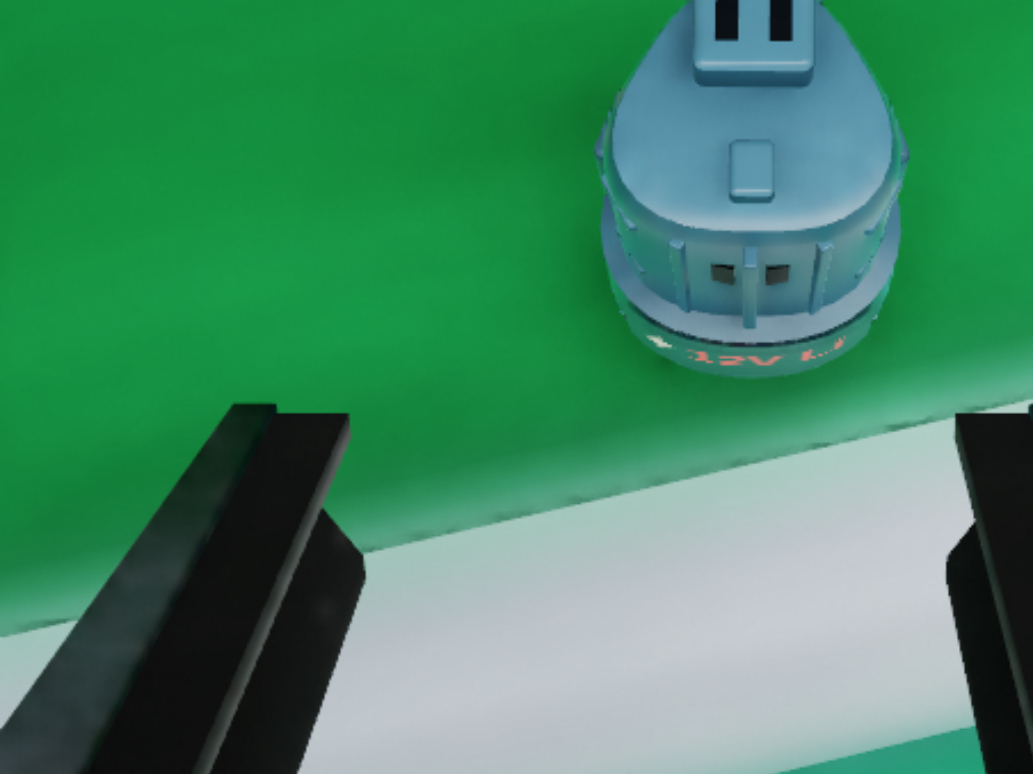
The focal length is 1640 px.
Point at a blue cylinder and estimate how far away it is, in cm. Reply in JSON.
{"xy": [700, 144], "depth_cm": 20.0}
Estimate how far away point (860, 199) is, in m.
0.199
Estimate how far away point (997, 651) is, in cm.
15.2
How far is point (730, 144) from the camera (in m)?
0.197
